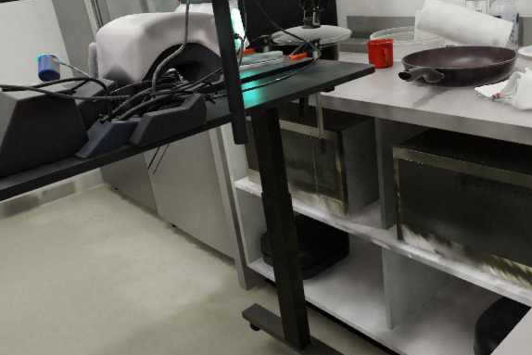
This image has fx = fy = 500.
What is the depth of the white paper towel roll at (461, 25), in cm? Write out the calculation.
Real span ≈ 28.1 cm
Edges: (420, 12), (507, 40)
Span in the image = √((507 − 420)² + (40 − 12)²) = 91 px
Distance from the camera = focal length × real span ÷ span in the image = 500 × 28.1 ÷ 91 = 154.4 cm
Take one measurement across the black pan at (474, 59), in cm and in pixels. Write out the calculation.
Real span ≈ 28.3 cm
Edges: (403, 66), (514, 66)
Span in the image = 514 − 403 = 111 px
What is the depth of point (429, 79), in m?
1.24
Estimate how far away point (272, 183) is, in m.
1.35
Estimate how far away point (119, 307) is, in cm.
211.5
